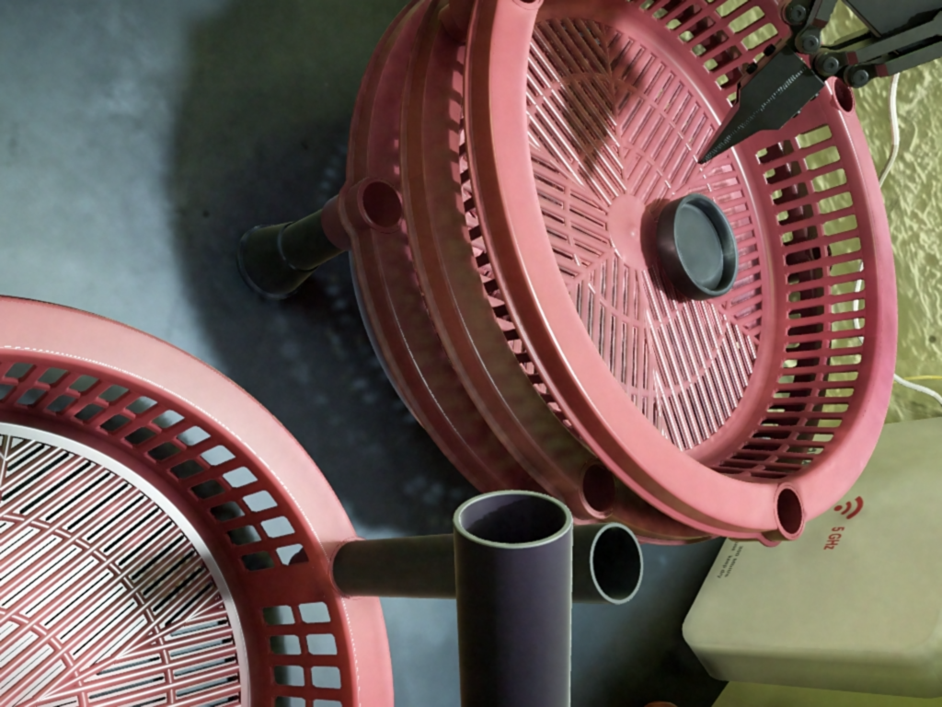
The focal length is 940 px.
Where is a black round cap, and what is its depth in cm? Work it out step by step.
Location: (686, 248)
Endpoints: (680, 198), (714, 298)
Apparent size = sqrt((714 - 680)**2 + (298 - 198)**2) = 106 px
True size ~ 5.4 cm
Depth = focal length * true size / apparent size = 940 * 5.4 / 106 = 47.9 cm
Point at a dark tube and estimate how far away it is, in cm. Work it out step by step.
Location: (527, 663)
Endpoints: (456, 598), (571, 598)
Apparent size = 571 - 456 = 115 px
True size ~ 2.3 cm
Depth = focal length * true size / apparent size = 940 * 2.3 / 115 = 18.8 cm
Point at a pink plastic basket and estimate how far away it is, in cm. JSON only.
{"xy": [602, 395], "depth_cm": 35.0}
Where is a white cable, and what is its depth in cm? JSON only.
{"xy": [881, 179], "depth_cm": 56.5}
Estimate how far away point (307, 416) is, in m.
0.469
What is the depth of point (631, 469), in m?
0.361
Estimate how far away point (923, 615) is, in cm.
51.4
